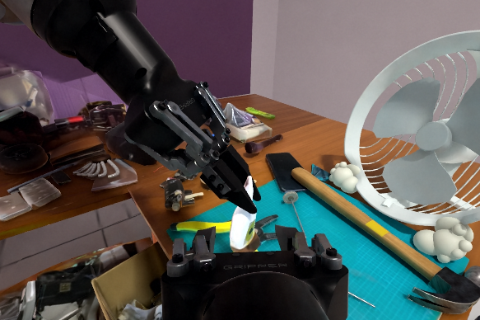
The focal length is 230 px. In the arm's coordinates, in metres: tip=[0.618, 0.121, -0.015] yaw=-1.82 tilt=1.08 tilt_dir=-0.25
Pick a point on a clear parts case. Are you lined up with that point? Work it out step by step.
Clear parts case: at (38, 194)
Going straight down, the gripper lands at: (244, 247)
Error right in the picture ~ -0.359 m
Error up in the picture ~ 0.190 m
Picture right, in the arm's axes = (cos(yaw), sin(yaw)) = (cos(-1.82), sin(-1.82)) = (-0.247, -0.969)
Picture up, in the arm's axes = (-sin(yaw), cos(yaw)) = (0.969, -0.247)
Move = error right * picture right + error up * picture up = -0.359 * (-0.247, -0.969) + 0.190 * (0.969, -0.247) = (0.273, 0.301) m
New position = tip + move = (0.618, 0.121) + (0.273, 0.301) = (0.891, 0.422) m
Distance to move = sqrt(0.273**2 + 0.301**2) = 0.406 m
Lined up (within 0.02 m)? 0.406 >= 0.02, so no
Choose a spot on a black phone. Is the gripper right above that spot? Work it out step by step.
Black phone: at (281, 172)
Going straight down, the gripper lands at: (244, 247)
Error right in the picture ~ 0.089 m
Error up in the picture ~ 0.237 m
Picture right, in the arm's axes = (cos(yaw), sin(yaw)) = (cos(-1.82), sin(-1.82)) = (-0.247, -0.969)
Picture up, in the arm's axes = (-sin(yaw), cos(yaw)) = (0.969, -0.247)
Move = error right * picture right + error up * picture up = 0.089 * (-0.247, -0.969) + 0.237 * (0.969, -0.247) = (0.208, -0.145) m
New position = tip + move = (0.618, 0.121) + (0.208, -0.145) = (0.826, -0.024) m
Distance to move = sqrt(0.208**2 + (-0.145)**2) = 0.254 m
Lined up (within 0.02 m)? 0.254 >= 0.02, so no
